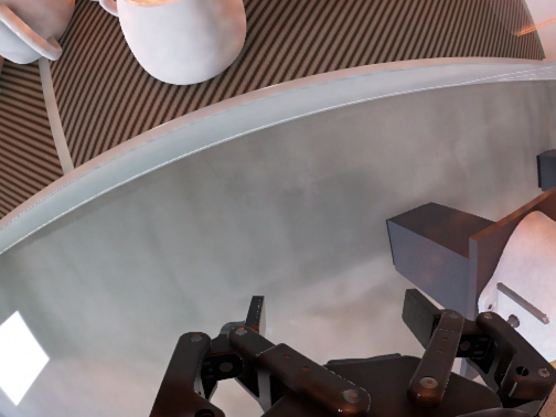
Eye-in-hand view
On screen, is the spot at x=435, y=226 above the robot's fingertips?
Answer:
yes
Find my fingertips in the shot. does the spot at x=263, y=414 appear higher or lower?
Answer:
lower
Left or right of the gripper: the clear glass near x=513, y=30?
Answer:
right
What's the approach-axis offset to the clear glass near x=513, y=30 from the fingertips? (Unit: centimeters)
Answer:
6.0 centimetres
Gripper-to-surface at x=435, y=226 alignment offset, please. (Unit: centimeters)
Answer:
21.6 centimetres to the right / 0.4 centimetres up
